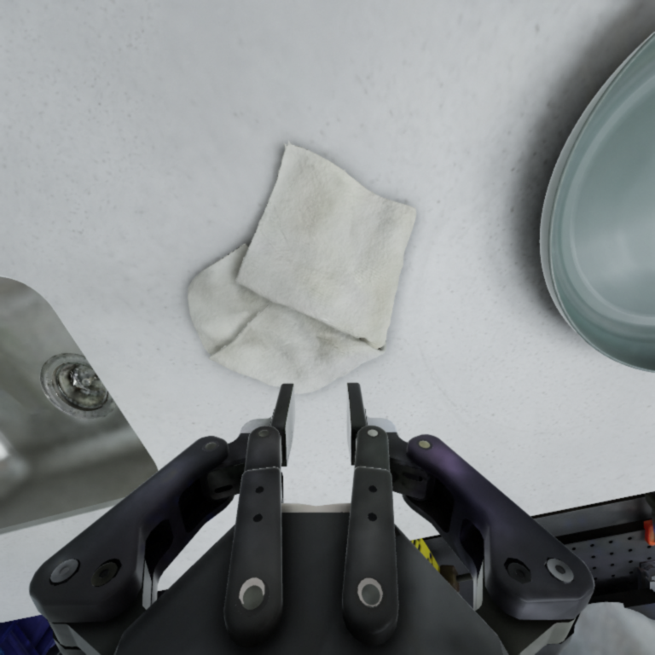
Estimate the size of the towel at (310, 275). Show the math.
True span ≈ 18.4 cm
Edge pixels: (254, 378), (361, 185)
Apparent span = √((361 - 254)² + (378 - 185)²) = 221 px
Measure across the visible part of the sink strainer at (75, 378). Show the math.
True span ≈ 7.8 cm
Edge pixels: (65, 363), (94, 406)
Apparent span = √((94 - 65)² + (406 - 363)²) = 52 px
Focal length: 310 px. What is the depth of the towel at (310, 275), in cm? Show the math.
Distance = focal length × true span / apparent span = 310 × 18.4 / 221 = 25.8 cm
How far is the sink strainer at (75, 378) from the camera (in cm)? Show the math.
Distance = focal length × true span / apparent span = 310 × 7.8 / 52 = 46.5 cm
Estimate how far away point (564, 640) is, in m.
0.077
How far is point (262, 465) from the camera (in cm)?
10.6
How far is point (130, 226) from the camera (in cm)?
25.3
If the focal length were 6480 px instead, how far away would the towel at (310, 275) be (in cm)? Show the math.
Distance = focal length × true span / apparent span = 6480 × 18.4 / 221 = 539.5 cm
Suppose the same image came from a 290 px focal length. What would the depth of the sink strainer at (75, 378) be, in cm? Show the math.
Distance = focal length × true span / apparent span = 290 × 7.8 / 52 = 43.5 cm
